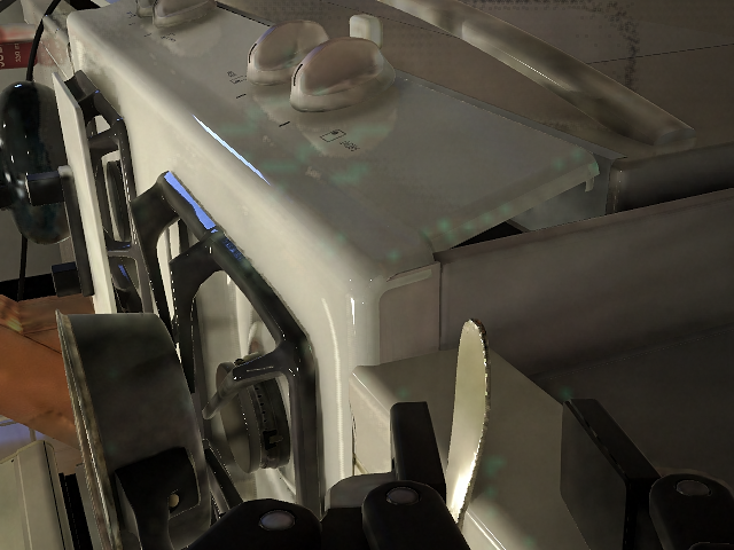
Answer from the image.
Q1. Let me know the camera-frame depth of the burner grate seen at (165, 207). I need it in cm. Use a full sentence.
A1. The camera is 52.4 cm from the burner grate seen at (165, 207).

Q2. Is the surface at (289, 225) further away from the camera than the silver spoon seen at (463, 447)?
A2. Yes

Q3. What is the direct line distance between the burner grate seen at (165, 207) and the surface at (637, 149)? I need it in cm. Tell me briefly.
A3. Just about 30.0 cm.

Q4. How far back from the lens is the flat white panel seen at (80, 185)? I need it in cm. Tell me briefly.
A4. 75.7 cm from the camera.

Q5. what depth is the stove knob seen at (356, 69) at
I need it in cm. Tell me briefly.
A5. It's 42.1 cm away.

